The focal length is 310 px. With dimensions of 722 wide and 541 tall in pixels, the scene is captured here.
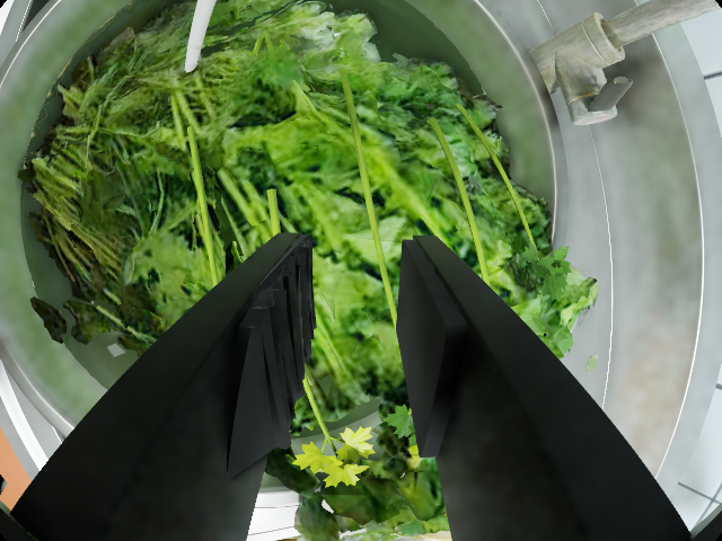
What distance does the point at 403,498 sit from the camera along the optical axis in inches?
4.90

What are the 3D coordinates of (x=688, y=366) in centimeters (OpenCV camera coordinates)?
(29.5, 8.7, 15.2)

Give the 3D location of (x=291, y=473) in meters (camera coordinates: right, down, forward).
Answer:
(-0.038, 0.111, 0.139)

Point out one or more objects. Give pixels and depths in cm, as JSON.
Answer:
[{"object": "green herb stem", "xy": [191, 132], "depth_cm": 15.0}, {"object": "herb sprig", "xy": [369, 200], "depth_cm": 14.3}, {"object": "leafy sprig", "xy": [355, 446], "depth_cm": 13.6}, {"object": "metal faucet", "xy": [582, 70], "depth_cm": 15.4}, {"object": "faucet handle", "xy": [618, 88], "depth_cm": 11.7}]

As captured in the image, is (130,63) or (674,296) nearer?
(130,63)

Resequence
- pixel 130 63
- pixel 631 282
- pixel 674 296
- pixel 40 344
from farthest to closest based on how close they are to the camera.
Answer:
pixel 631 282, pixel 674 296, pixel 130 63, pixel 40 344

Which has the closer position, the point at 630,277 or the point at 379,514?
the point at 379,514

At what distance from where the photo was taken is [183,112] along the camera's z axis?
0.16 meters

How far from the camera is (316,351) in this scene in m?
0.16

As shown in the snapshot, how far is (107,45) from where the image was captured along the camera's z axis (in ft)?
0.45

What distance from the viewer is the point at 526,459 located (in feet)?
0.06

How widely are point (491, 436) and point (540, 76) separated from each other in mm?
272

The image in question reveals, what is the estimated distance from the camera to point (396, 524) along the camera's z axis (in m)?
0.13

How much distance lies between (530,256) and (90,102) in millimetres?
294

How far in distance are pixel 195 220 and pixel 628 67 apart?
355mm

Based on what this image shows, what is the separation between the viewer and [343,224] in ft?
0.49

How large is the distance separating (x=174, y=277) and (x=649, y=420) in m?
0.44

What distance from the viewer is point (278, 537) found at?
165mm
